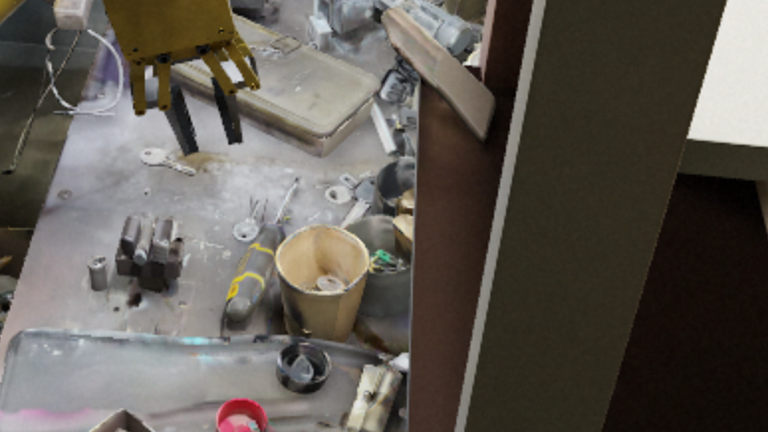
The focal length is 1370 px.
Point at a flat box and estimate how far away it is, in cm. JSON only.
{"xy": [338, 100], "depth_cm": 126.7}
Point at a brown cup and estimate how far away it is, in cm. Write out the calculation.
Position in the image: (330, 322)
Opposite edges: (303, 330), (332, 226)
Size in pixels = √((332 - 303)² + (330 - 226)²) = 108 px
Real size ≈ 8.5 cm
Distance from the camera = focal length · real size / size in pixels = 1370 · 8.5 / 108 = 107.8 cm
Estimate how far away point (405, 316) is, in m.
1.117
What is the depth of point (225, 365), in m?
1.046
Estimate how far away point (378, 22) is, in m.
1.428
